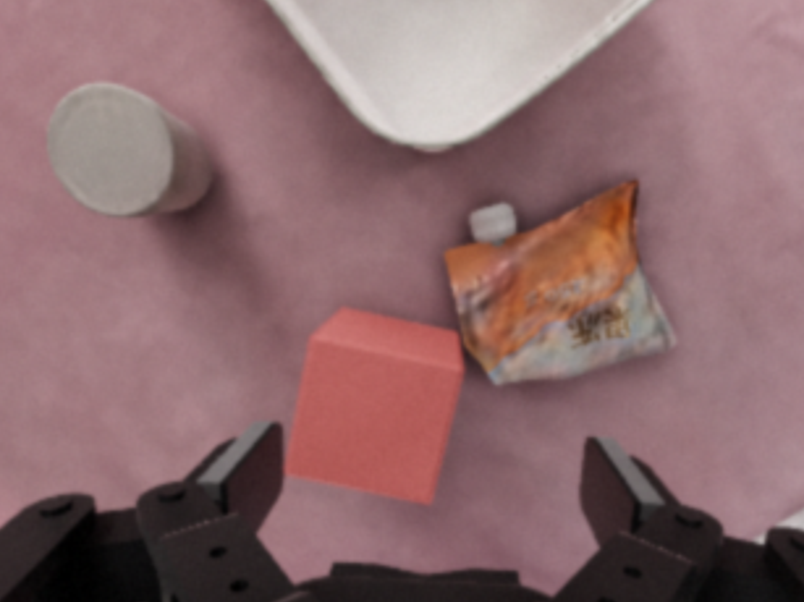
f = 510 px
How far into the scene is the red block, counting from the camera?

229 millimetres

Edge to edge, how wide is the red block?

70 millimetres

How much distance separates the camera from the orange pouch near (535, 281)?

256 millimetres

